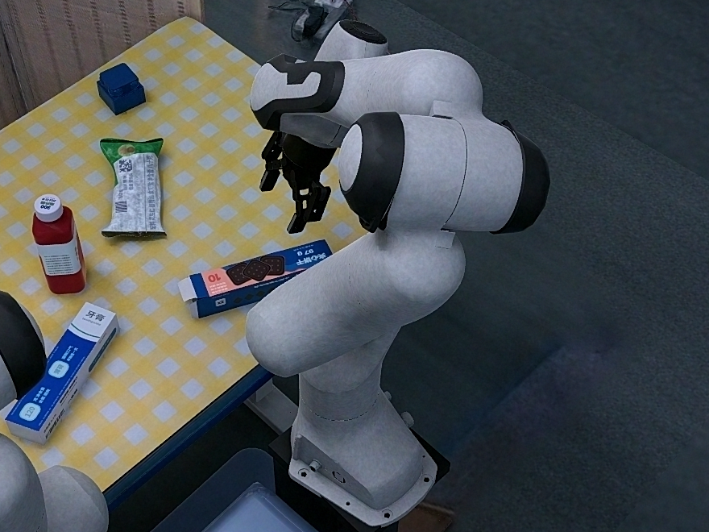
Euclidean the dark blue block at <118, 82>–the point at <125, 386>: 0.62m.
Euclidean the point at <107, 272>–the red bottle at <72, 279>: 0.07m.
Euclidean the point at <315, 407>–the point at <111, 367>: 0.40m.
